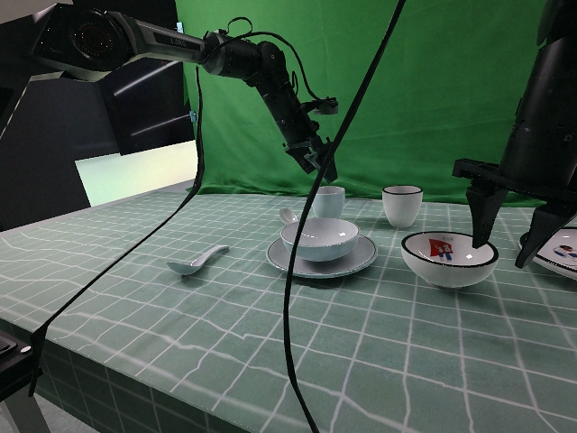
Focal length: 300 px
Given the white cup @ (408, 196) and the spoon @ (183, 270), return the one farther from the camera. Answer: white cup
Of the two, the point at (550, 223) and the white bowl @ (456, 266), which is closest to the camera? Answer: point at (550, 223)
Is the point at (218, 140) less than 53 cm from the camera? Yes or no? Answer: no
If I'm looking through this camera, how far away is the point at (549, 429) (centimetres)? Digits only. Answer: 20.8
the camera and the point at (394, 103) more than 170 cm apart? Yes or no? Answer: no
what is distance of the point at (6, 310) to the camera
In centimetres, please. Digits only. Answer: 42.2
